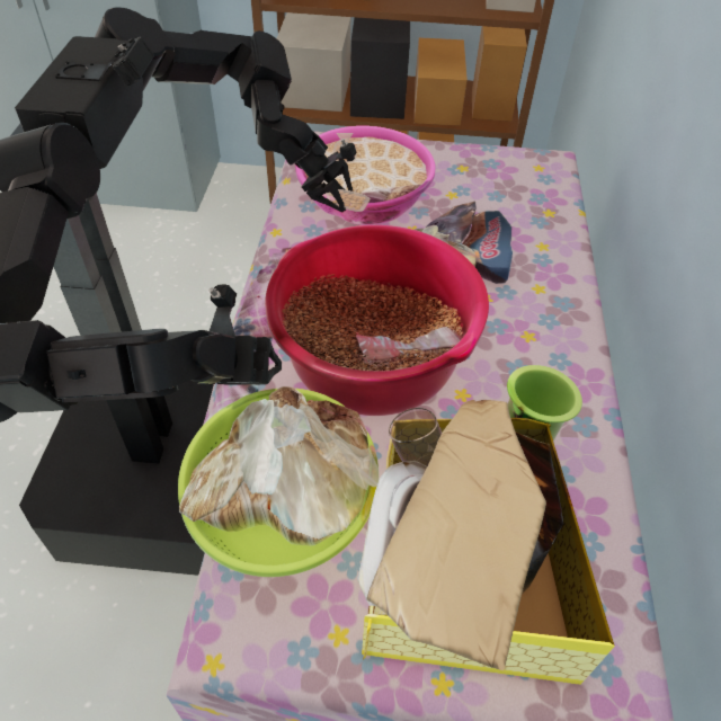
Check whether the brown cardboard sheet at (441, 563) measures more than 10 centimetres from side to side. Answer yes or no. Yes.
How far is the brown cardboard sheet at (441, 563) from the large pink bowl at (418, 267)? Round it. 72 centimetres.
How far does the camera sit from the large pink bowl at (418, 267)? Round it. 145 centimetres.
